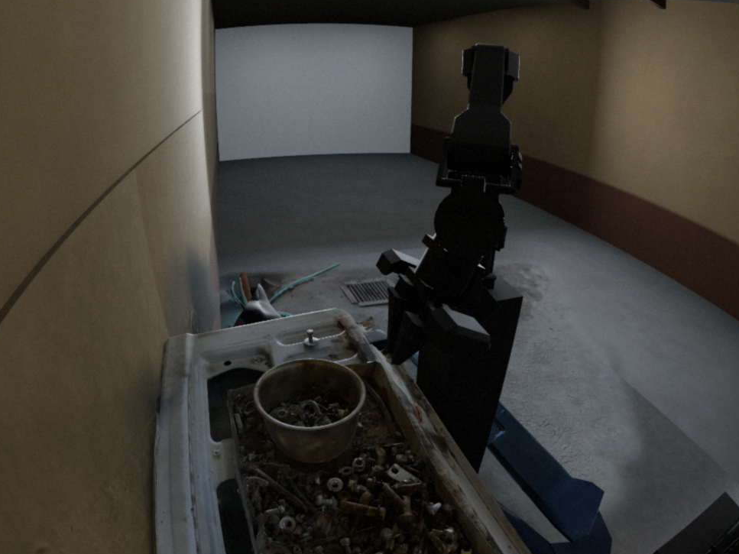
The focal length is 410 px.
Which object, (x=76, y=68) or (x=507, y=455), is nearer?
(x=76, y=68)

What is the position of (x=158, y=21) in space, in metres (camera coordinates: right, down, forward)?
(-0.593, -0.721, 0.880)

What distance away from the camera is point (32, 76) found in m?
0.252

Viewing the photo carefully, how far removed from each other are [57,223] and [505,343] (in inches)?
29.09

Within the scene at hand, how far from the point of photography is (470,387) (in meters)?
0.774

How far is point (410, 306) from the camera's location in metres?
0.458

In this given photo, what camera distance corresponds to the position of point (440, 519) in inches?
15.75

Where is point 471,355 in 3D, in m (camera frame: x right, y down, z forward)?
(0.096, 0.074, 0.371)

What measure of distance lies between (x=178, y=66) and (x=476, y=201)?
1.581m

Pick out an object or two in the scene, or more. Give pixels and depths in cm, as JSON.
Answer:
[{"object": "round container", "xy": [267, 393], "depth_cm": 50.5}]

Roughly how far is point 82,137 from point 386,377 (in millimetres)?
546

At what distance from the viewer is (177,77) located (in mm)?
1361

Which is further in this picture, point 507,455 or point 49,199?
point 507,455

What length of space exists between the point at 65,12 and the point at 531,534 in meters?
1.401

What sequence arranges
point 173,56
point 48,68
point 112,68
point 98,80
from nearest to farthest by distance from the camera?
point 48,68 → point 98,80 → point 112,68 → point 173,56

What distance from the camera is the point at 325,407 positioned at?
531 millimetres

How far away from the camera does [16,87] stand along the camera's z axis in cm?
22.6

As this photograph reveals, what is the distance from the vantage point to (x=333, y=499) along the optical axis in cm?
43.2
